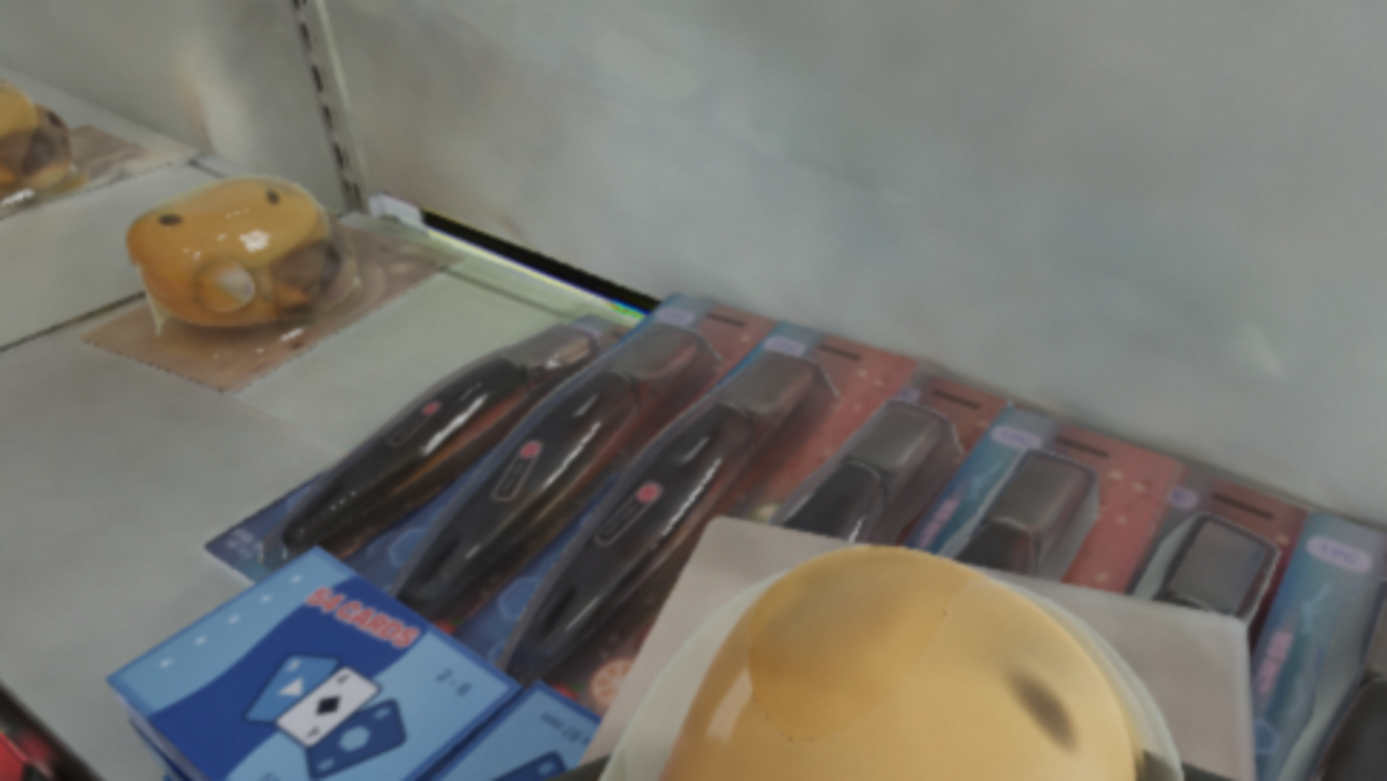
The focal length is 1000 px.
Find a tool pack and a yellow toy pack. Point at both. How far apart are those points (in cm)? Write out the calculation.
Tool pack: pixel (521, 476), depth: about 35.7 cm
Yellow toy pack: pixel (218, 267), depth: about 49.3 cm
Offset in the image plane: about 21.5 cm
Depth offset = 49.3 - 35.7 = 13.6 cm
Distance = sqrt(offset in the image plane^2 + depth offset^2) = sqrt(21.5^2 + 13.6^2) = 25.4 cm
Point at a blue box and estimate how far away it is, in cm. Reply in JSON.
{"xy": [284, 713], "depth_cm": 24.3}
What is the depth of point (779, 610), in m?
0.129
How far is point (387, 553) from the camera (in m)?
0.359
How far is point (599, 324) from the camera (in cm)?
53.7
